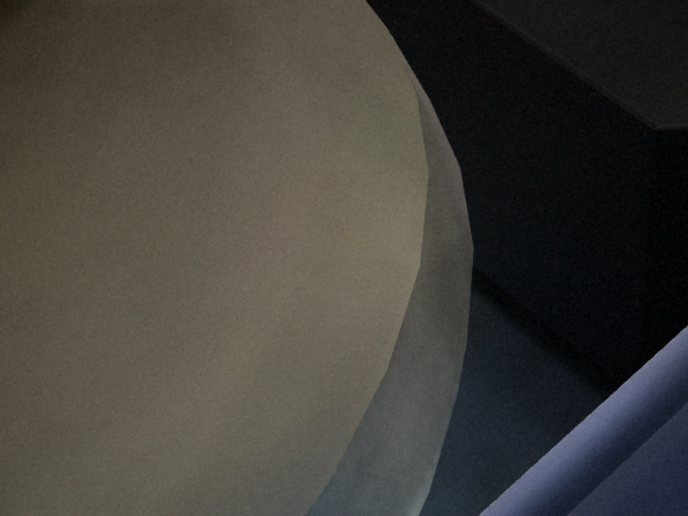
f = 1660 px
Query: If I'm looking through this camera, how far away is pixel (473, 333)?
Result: 892 millimetres
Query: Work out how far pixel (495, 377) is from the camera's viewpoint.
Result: 876 millimetres
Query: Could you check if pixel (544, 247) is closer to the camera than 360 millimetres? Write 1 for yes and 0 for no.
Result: 0
